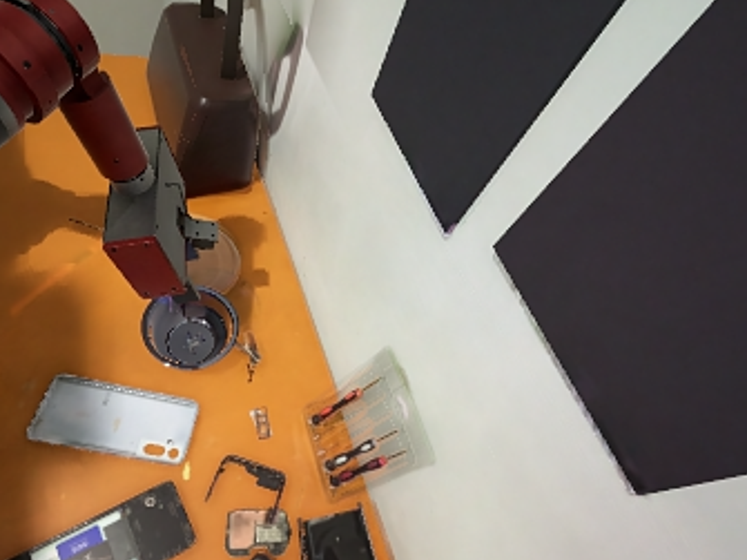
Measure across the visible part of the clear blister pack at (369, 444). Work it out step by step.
Physical span ≈ 12.6 cm
Edge pixels: (343, 378), (385, 483)
Apparent span = √((385 − 343)² + (483 − 378)²) = 113 px
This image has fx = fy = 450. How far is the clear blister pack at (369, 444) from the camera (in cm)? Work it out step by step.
Depth = focal length × physical span / apparent span = 450 × 12.6 / 113 = 50.2 cm
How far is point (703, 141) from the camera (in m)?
0.190
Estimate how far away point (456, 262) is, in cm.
35.8
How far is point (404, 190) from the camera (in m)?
0.408
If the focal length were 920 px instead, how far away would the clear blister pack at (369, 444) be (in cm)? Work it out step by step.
Depth = focal length × physical span / apparent span = 920 × 12.6 / 113 = 102.6 cm
